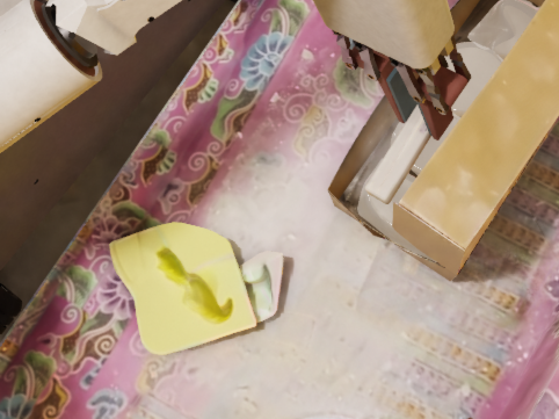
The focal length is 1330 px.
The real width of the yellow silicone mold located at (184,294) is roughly 3 inches.
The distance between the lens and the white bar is 36 inches.
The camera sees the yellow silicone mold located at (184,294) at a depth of 37 inches.
